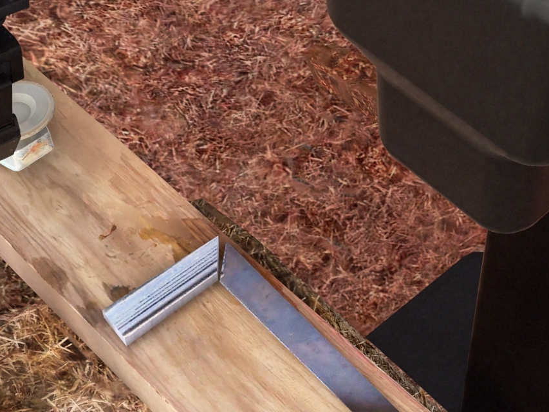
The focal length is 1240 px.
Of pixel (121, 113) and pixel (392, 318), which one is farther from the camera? pixel (121, 113)
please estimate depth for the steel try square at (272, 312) 1.21 metres
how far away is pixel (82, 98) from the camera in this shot 2.51 metres
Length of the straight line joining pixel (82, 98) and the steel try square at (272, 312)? 1.39 metres
